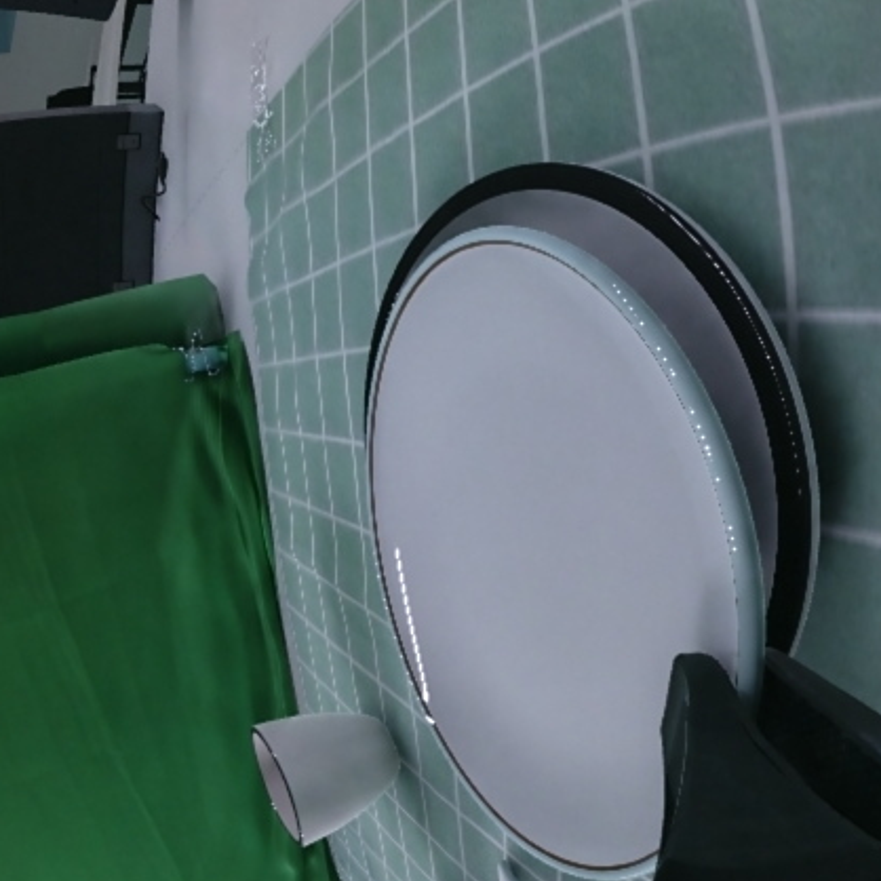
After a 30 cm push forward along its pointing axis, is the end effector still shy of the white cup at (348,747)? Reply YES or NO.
NO

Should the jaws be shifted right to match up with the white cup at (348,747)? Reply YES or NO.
NO

